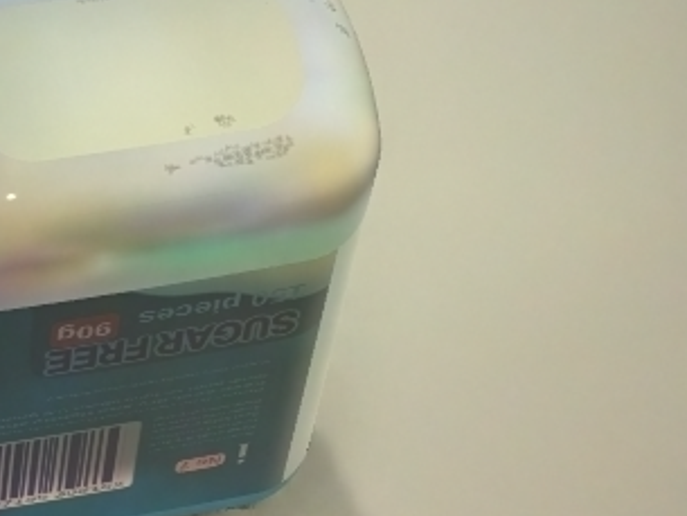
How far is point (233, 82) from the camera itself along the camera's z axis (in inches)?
17.52

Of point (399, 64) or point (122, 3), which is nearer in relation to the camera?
point (122, 3)

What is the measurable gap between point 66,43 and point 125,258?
0.028 metres

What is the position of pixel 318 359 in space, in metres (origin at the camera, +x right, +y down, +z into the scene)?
(-0.003, 0.014, 0.486)

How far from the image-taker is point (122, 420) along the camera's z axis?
48.2 centimetres

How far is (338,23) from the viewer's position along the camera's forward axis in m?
0.454

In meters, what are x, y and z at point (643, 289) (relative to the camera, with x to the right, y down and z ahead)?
(0.046, 0.005, 0.550)

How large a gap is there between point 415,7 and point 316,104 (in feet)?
0.423

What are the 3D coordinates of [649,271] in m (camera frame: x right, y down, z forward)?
(0.047, 0.002, 0.552)

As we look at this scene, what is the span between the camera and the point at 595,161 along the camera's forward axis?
0.561 meters

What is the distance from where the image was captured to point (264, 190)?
0.442m

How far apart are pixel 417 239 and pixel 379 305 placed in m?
0.013

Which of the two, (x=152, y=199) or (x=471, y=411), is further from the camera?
(x=471, y=411)

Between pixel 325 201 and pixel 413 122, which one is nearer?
pixel 325 201

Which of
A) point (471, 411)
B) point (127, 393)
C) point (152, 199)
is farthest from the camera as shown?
point (471, 411)

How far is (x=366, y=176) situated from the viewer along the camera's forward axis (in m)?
0.449

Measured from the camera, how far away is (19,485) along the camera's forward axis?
1.611ft

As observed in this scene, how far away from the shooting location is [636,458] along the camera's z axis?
535 mm

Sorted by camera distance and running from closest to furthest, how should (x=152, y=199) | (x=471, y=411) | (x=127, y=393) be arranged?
(x=152, y=199) → (x=127, y=393) → (x=471, y=411)

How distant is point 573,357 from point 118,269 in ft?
0.383

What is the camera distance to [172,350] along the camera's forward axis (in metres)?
0.468

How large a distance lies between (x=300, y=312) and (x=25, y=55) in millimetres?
53

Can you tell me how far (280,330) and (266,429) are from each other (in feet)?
0.094
